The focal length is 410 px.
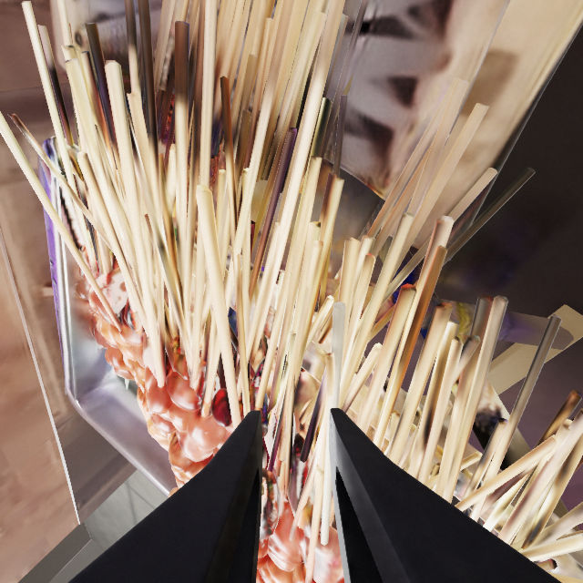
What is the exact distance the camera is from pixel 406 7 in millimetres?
142

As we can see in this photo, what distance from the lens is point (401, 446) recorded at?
0.441ft

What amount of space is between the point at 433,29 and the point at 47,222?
0.24 m

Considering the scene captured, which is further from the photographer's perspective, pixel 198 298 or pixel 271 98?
pixel 198 298

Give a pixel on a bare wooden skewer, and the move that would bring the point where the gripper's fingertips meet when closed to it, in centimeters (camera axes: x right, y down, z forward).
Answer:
(262, 12), offset (-1.3, -15.3, 5.5)

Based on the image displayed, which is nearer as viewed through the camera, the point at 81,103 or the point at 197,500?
the point at 197,500

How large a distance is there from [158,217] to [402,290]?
8.1cm

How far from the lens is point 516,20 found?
12.5cm

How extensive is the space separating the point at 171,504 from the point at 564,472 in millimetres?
116

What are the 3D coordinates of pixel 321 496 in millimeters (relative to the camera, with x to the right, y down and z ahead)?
(11, 80, 158)

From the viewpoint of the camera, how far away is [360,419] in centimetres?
14.1

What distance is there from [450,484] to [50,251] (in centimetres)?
27.1

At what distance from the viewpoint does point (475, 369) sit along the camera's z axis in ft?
0.41

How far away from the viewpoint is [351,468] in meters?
0.08

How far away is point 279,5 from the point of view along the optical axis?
16.8 centimetres

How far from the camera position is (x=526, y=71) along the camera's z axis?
0.429ft

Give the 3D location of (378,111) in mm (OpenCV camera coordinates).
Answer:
(35, -73, 164)

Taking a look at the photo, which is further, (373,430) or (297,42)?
(373,430)
